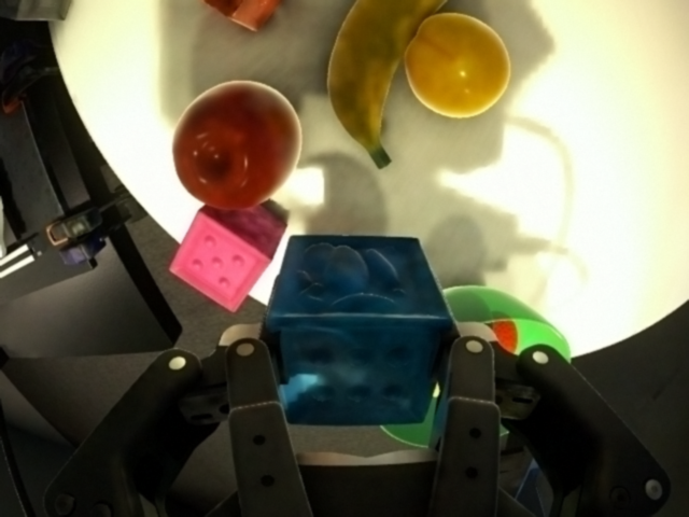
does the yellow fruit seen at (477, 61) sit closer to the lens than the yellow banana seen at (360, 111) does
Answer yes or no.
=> yes
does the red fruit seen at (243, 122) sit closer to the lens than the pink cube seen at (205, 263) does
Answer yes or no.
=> yes
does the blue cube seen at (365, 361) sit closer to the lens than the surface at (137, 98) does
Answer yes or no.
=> yes
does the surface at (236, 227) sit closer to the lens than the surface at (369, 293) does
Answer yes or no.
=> no
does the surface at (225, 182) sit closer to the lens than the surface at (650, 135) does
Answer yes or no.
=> yes
